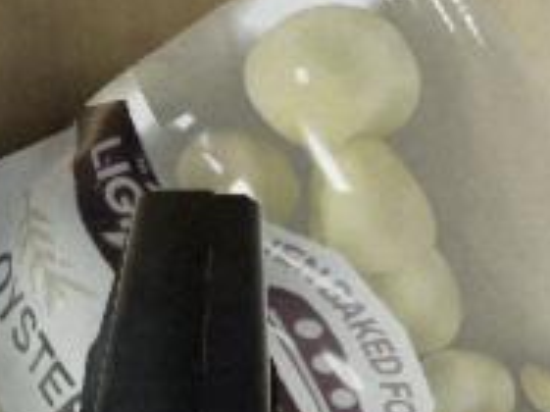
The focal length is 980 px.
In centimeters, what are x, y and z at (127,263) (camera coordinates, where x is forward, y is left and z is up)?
(7.3, 1.1, -0.4)

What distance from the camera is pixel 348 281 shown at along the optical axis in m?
0.128

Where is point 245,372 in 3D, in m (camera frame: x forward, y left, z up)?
(0.062, 0.002, -0.011)

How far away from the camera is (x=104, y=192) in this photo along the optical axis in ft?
0.402

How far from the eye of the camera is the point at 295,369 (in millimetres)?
125

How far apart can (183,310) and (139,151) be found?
0.194 ft

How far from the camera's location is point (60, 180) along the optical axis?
0.126 metres

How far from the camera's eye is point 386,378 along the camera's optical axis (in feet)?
0.417

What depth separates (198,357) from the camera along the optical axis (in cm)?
6.3

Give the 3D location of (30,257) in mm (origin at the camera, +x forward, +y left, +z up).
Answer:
(123, 31, -7)

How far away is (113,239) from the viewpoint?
122 millimetres

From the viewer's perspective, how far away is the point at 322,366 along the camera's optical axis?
12.6cm

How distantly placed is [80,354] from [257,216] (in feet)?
0.174

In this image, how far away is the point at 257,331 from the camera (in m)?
0.067
